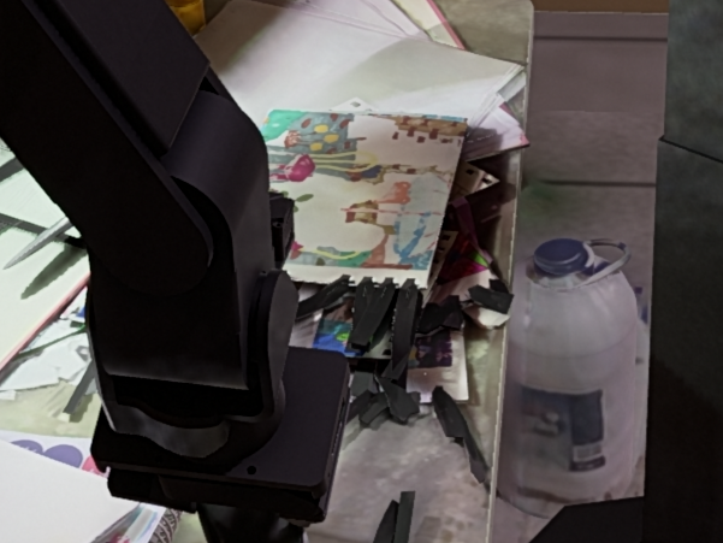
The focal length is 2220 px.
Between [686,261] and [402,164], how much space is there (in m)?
0.21

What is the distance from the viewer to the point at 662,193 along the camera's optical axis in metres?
1.29

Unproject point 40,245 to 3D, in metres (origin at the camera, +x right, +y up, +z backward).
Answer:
(-0.196, 0.016, -1.362)

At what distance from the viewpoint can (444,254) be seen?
1.36 metres

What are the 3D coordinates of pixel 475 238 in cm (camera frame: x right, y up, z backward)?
(7.1, 2.0, -138.5)

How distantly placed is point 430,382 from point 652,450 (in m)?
0.21

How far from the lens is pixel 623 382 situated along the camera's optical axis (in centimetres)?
225.0

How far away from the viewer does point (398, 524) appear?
1.18m

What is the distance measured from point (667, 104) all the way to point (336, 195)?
9.49 inches

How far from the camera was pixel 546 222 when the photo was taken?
2749 mm

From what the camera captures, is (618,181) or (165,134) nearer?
(165,134)

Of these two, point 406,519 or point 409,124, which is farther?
point 409,124

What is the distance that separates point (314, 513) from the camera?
945 millimetres

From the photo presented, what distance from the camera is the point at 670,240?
1308mm

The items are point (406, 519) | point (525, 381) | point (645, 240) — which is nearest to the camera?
point (406, 519)

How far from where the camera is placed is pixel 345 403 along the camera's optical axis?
3.201 ft

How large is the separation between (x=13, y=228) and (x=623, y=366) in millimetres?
968
